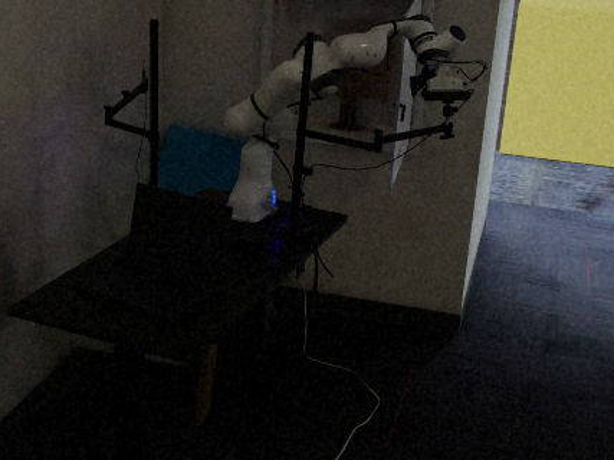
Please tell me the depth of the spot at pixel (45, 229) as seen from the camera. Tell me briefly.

Depth: 3.50 m.

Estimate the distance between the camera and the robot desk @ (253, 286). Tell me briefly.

Maybe 2.86 m.

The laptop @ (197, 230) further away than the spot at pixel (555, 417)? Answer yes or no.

No.

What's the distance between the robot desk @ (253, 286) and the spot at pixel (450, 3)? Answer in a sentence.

It comes to 1.71 m.

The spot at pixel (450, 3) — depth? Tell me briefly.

3.89 m from the camera.

